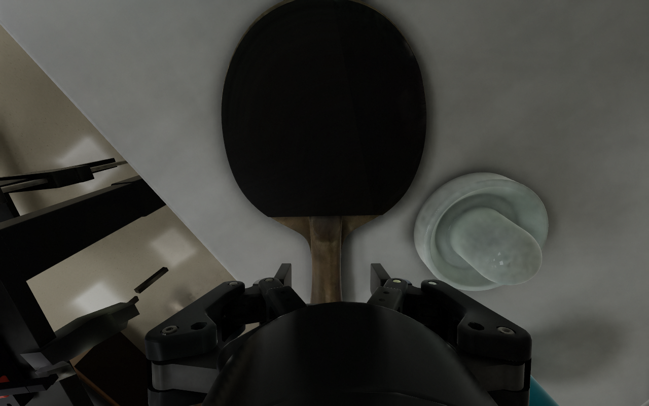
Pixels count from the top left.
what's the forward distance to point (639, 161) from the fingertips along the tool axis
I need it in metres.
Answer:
0.020 metres forward.
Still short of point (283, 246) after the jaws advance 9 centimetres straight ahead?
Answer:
nope
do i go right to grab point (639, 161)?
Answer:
yep
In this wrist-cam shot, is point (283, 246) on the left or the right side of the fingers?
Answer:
Point (283, 246)? left.
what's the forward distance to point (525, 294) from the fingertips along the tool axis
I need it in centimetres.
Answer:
Point (525, 294) is 5.5 centimetres ahead.
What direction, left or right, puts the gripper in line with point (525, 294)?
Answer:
My answer: right.
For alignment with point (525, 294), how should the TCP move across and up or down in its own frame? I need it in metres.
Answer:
The gripper should go 0.191 metres right and 0.038 metres down.
